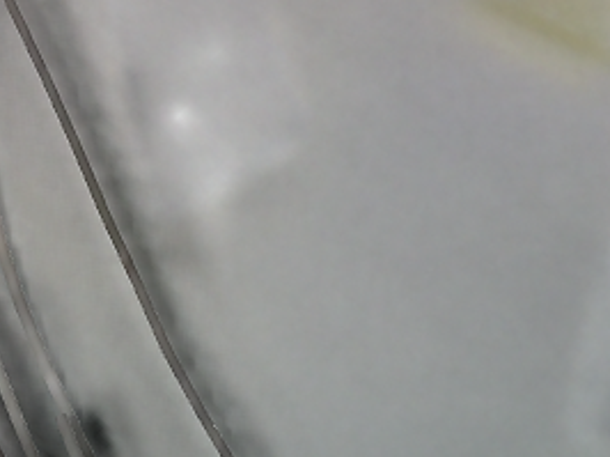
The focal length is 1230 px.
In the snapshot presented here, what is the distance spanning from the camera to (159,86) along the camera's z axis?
6.29 inches

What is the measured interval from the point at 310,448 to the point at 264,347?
1.4 cm

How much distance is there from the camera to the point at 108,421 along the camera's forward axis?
0.151 meters

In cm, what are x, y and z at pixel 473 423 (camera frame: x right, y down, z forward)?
(2.0, 2.4, 14.8)

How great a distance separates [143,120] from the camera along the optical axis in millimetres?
159

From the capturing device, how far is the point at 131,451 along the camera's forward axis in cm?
15.0

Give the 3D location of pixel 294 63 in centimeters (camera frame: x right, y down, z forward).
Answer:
(-0.1, -2.1, 15.9)

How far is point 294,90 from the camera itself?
15.8cm

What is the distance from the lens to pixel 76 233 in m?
0.156

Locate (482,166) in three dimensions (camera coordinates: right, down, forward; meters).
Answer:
(0.022, -0.008, 0.155)

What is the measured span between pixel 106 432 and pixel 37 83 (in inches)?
1.80

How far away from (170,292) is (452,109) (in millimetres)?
42

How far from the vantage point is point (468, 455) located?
147 mm

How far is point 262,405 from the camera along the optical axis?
15.0 cm

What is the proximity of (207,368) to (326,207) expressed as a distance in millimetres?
25

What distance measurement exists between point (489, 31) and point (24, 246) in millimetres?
65

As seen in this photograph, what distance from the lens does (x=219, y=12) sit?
0.529 feet
